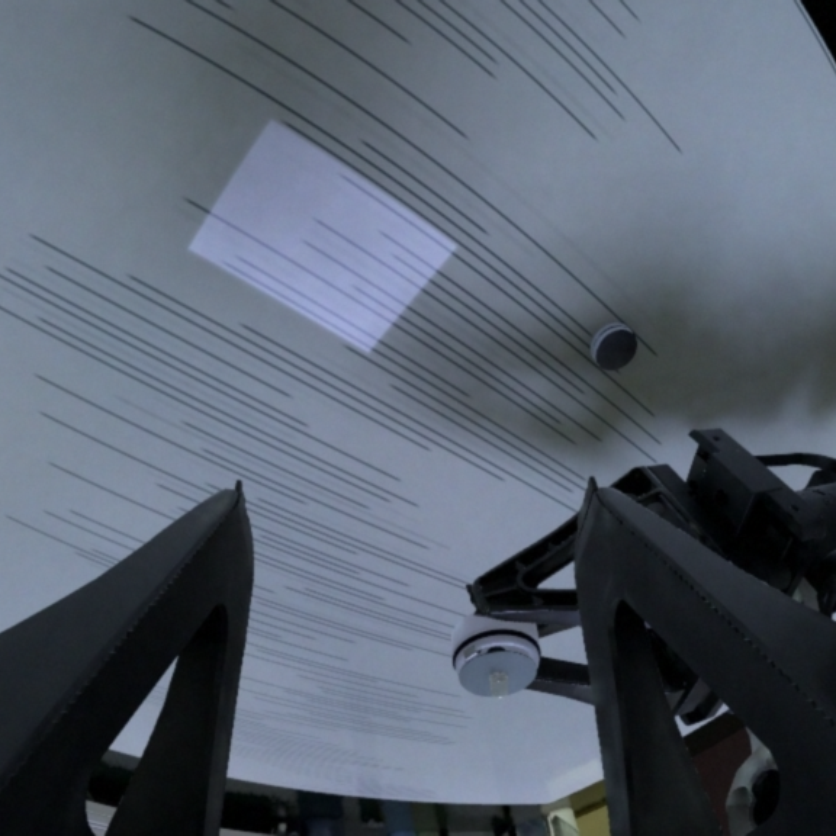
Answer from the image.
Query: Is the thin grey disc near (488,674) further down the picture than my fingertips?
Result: Yes.
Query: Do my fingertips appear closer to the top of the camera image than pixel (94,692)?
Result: Yes.
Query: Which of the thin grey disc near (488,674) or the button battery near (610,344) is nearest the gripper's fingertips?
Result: The thin grey disc.
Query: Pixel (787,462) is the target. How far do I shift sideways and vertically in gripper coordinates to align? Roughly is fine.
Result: Right 20cm, down 8cm.
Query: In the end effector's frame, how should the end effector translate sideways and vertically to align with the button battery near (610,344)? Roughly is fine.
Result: Right 9cm, down 3cm.
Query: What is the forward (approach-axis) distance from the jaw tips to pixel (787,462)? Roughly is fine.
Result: 12cm.
